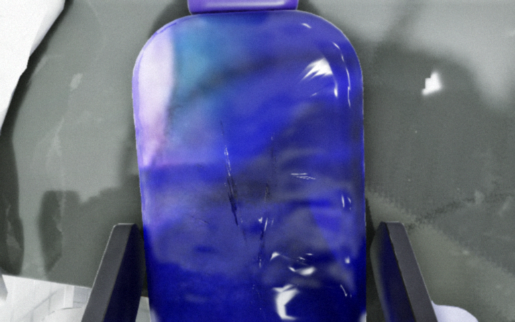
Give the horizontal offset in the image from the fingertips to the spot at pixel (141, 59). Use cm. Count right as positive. -3.4
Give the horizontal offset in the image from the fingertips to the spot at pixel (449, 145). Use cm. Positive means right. 7.2
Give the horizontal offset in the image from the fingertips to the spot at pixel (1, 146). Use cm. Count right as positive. -10.1
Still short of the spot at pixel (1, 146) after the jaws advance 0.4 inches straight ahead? Yes.
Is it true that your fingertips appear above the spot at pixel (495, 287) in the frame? Yes.
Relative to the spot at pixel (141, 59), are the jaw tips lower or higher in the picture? Lower.
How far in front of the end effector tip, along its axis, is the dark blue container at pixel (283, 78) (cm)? 0.8
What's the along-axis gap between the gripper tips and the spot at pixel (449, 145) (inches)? 0.7
